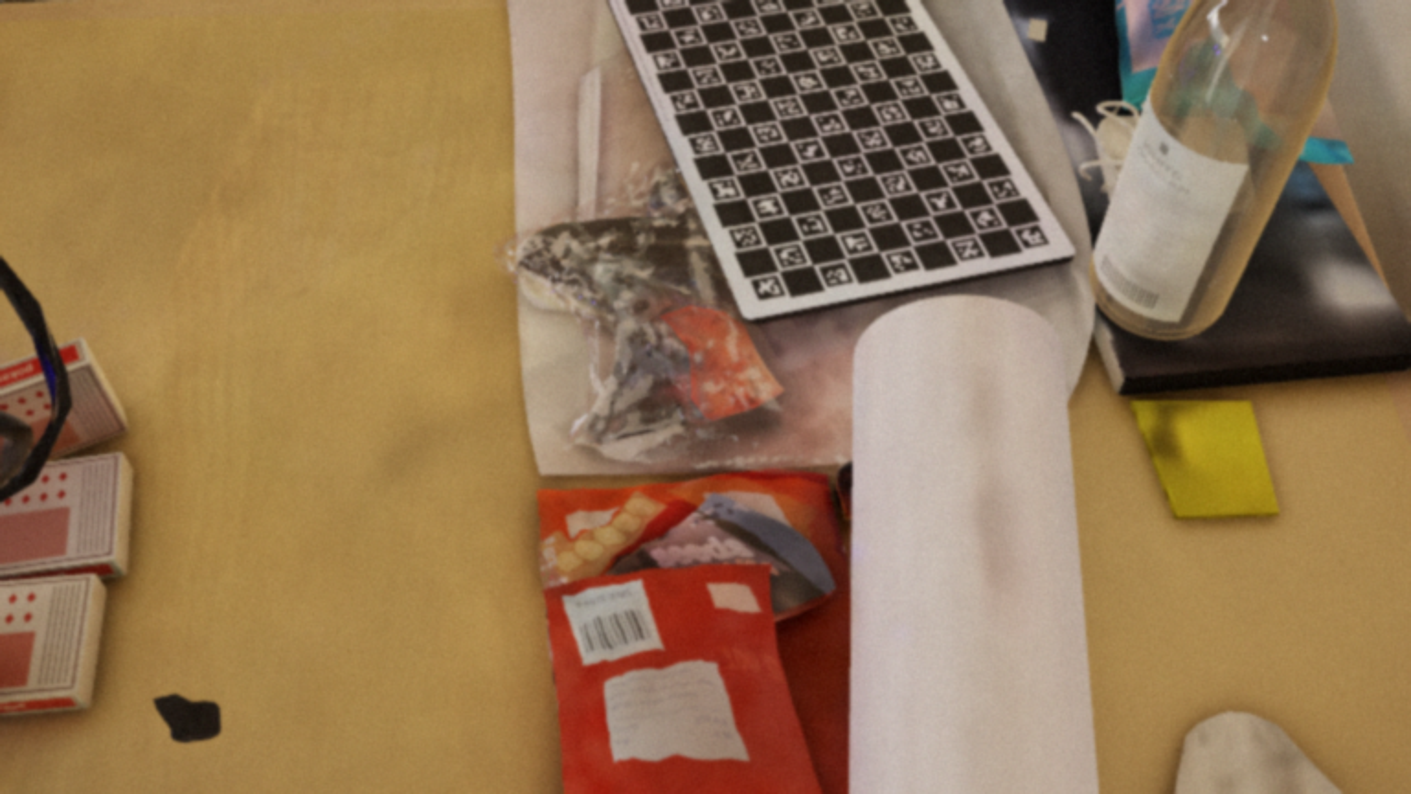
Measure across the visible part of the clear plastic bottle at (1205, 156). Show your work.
Real size ≈ 7.7 cm
Edge pixels: (1135, 131), (1284, 185)
Size in pixels = sqrt((1284 - 1135)^2 + (185 - 131)^2) = 158 px
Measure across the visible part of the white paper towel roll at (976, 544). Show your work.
Real size ≈ 10.3 cm
Edge pixels: (852, 544), (1078, 544)
Size in pixels = 1078 - 852 = 226 px
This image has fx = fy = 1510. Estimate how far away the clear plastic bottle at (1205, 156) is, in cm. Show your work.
Depth = focal length * real size / size in pixels = 1510 * 7.7 / 158 = 73.6 cm
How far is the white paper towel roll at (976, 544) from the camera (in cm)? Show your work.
Depth = focal length * real size / size in pixels = 1510 * 10.3 / 226 = 68.8 cm
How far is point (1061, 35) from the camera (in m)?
0.983
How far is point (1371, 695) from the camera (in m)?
0.744
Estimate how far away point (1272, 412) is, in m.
0.839
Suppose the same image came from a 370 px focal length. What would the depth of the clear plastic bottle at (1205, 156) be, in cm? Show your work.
Depth = focal length * real size / size in pixels = 370 * 7.7 / 158 = 18.0 cm
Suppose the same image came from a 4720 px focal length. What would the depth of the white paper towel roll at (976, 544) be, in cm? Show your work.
Depth = focal length * real size / size in pixels = 4720 * 10.3 / 226 = 215.1 cm
